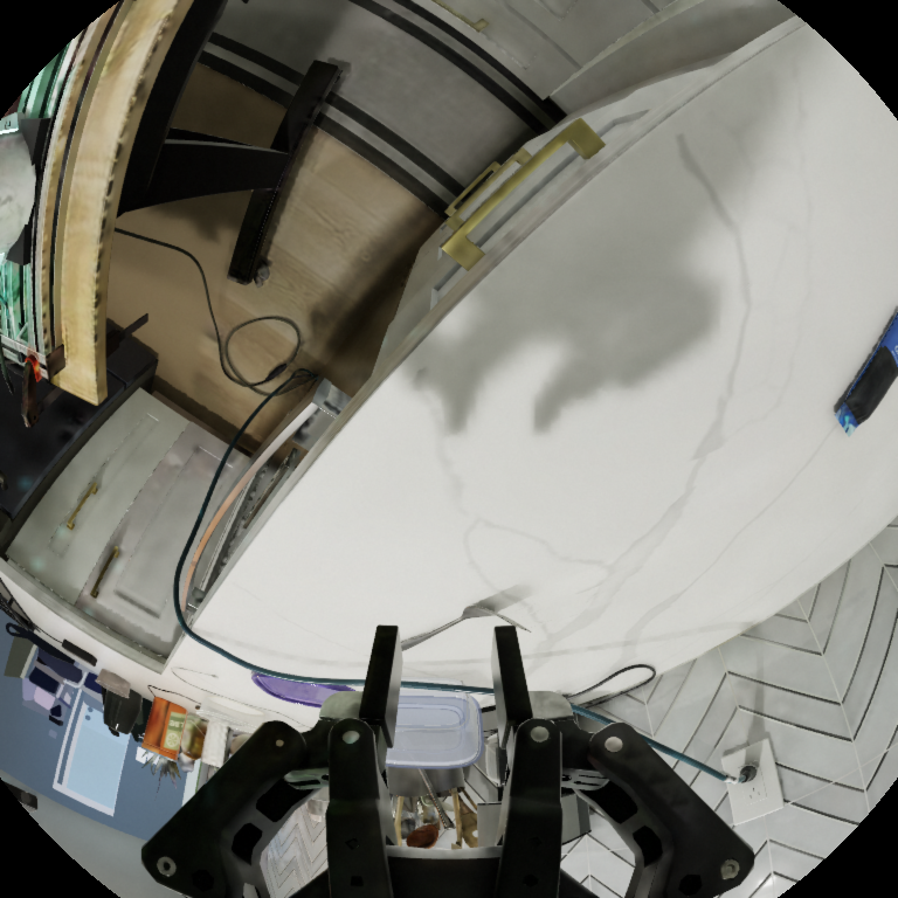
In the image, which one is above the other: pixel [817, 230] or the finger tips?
In the image, pixel [817, 230] is above the finger tips.
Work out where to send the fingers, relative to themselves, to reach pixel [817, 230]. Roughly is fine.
To get to pixel [817, 230]: 19 cm to the right, 17 cm up and 5 cm forward.
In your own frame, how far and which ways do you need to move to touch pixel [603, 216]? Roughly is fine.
Travel 6 cm to the right, 15 cm up and 5 cm forward.
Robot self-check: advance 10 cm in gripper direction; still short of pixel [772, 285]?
no
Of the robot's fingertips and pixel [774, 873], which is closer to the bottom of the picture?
Pixel [774, 873] is nearer the bottom of the picture than the robot's fingertips.
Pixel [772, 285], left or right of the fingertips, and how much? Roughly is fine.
16 cm to the right or so.
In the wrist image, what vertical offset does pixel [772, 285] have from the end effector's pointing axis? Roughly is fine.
Offset is 14 cm up.
